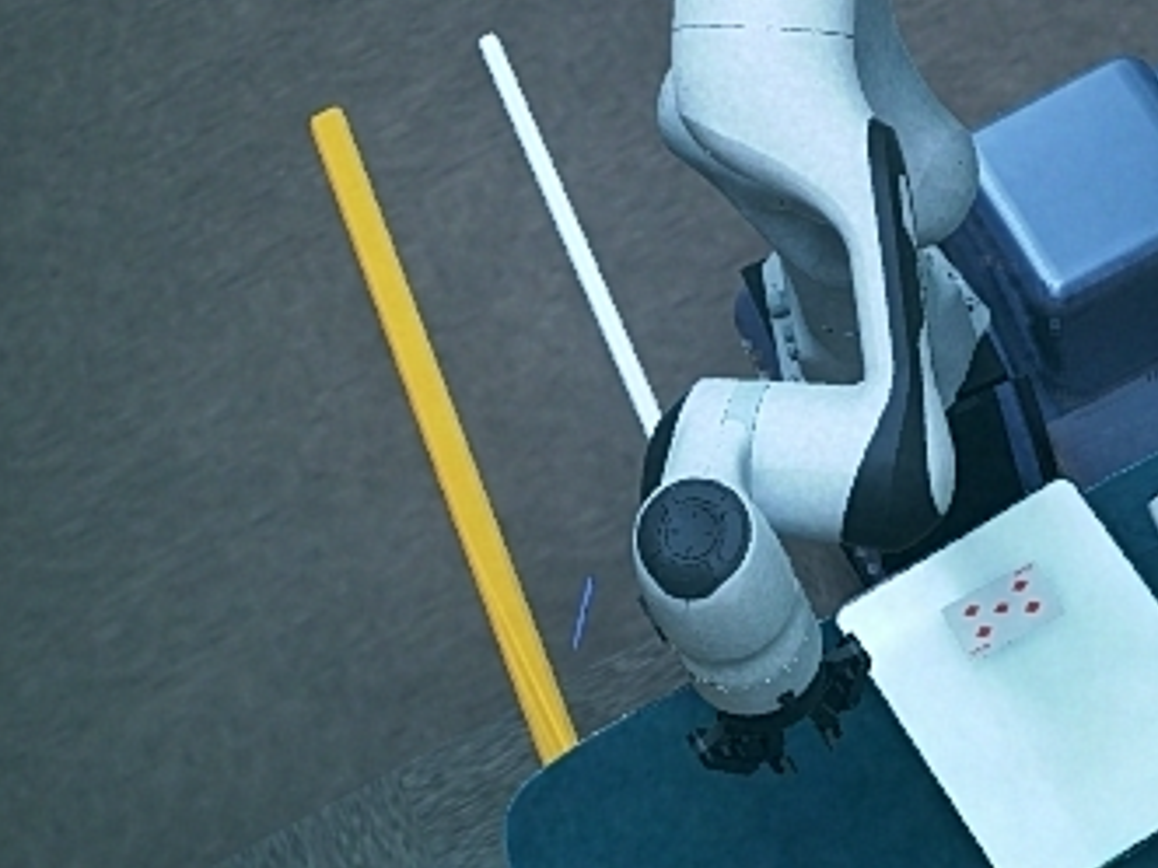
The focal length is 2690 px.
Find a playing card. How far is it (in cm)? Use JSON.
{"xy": [1023, 589], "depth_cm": 216.0}
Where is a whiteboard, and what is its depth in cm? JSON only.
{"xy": [1110, 691], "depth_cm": 211.2}
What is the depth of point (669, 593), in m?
1.554
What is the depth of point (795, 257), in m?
2.067
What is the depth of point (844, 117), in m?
1.603
